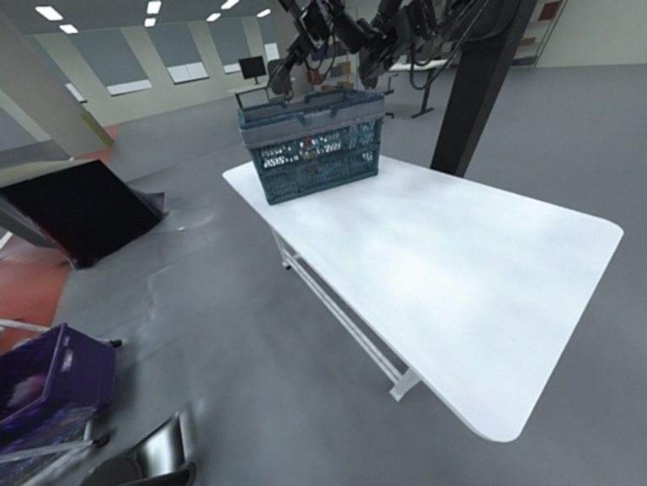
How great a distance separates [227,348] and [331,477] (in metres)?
0.754

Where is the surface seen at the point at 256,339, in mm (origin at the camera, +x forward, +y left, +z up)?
(1120, 394, -567)

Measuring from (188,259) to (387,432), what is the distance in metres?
1.820

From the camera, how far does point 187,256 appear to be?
170.7cm

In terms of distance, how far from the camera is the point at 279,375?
97.9 cm

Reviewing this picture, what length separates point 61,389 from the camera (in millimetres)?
750

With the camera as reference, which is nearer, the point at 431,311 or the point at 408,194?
the point at 431,311

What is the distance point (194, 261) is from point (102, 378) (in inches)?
34.48

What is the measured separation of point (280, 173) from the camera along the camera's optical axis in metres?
0.603

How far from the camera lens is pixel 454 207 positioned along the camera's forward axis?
1.807 feet

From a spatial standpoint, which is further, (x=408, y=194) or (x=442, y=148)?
(x=442, y=148)

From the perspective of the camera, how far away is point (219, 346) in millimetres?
1120

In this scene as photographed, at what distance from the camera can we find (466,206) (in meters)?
0.547

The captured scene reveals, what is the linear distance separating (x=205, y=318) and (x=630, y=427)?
2.020 meters

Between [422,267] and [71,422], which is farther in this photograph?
[71,422]

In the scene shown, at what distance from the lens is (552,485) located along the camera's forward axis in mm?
654

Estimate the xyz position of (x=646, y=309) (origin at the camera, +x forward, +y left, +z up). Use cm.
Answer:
(98.2, -166.6, -34.1)
